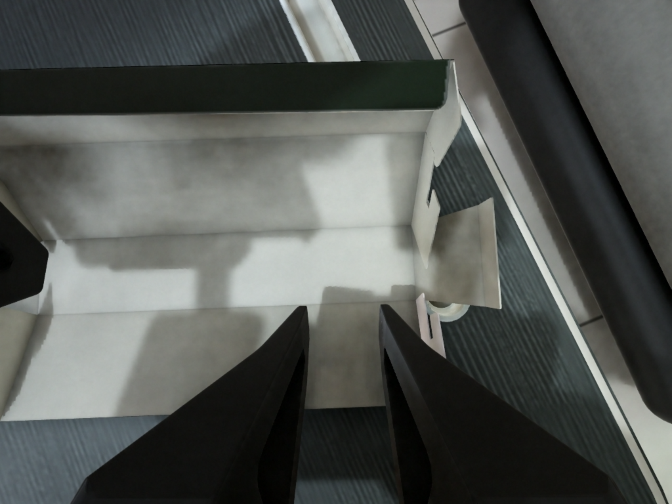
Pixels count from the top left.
(1) Point (66, 476) or point (203, 102), farther from camera?
Solution: point (66, 476)
(2) Point (218, 125) or point (613, 195), farther from camera?
Solution: point (613, 195)
(3) What's the distance from my viewpoint to point (197, 326) in inches?
Solution: 5.3 in
